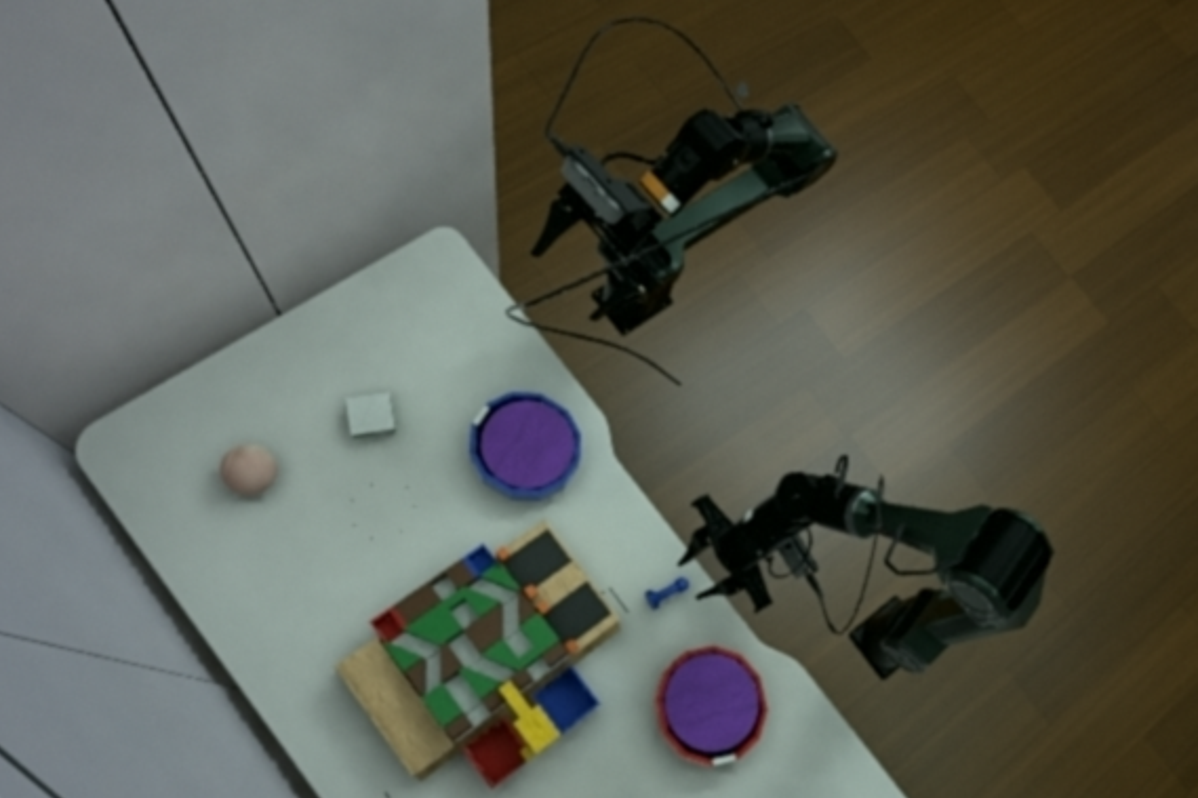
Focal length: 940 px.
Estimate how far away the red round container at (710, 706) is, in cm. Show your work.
Physical span ≈ 15.1 cm
Edges: (697, 648), (722, 761)
Apparent span = sqrt((722 - 697)^2 + (761 - 648)^2) = 116 px
Depth = focal length * physical span / apparent span = 940 * 15.1 / 116 = 122.4 cm
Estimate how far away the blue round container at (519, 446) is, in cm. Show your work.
Physical span ≈ 15.1 cm
Edges: (469, 446), (581, 446)
Apparent span = 581 - 469 = 112 px
Depth = focal length * physical span / apparent span = 940 * 15.1 / 112 = 126.7 cm
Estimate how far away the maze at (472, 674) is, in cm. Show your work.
Physical span ≈ 31.8 cm
Edges: (385, 737), (596, 587)
Apparent span = sqrt((596 - 385)^2 + (737 - 587)^2) = 259 px
Depth = focal length * physical span / apparent span = 940 * 31.8 / 259 = 115.4 cm
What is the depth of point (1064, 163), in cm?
259.9
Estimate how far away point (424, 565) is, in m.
1.269
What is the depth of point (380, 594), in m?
1.248
